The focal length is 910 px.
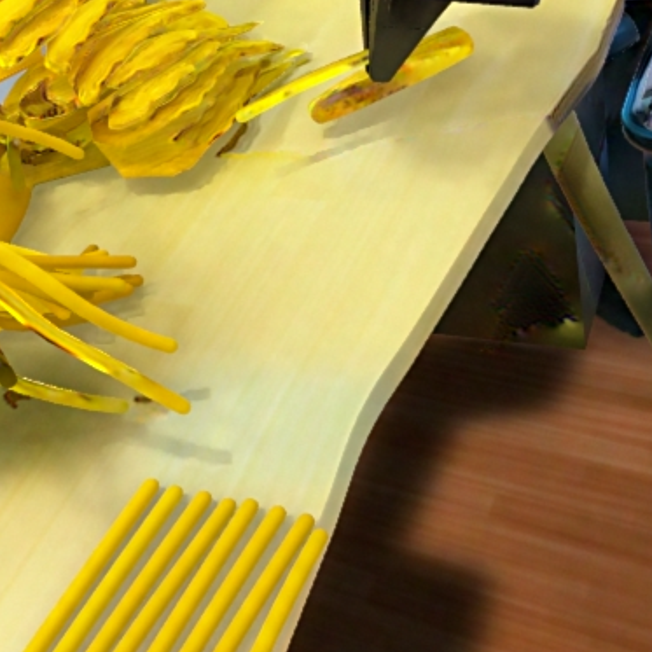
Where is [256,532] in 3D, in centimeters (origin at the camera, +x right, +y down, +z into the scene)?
(-2.5, 7.6, 32.9)

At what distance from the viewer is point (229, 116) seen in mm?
519

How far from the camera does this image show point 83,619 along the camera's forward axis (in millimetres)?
321

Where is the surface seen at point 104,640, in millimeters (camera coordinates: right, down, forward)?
(-77, 109, 313)

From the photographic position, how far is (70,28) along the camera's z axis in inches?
19.36

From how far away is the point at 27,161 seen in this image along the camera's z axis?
1.816 ft

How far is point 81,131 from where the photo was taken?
557 millimetres

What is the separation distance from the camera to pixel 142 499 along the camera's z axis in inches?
13.92

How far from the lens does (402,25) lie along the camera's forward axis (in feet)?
1.468

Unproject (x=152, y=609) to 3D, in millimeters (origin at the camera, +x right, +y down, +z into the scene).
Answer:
(-61, 100, 317)

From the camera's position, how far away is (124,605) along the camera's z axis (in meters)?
0.321

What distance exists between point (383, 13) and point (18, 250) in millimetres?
206

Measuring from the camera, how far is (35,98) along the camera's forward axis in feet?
1.701
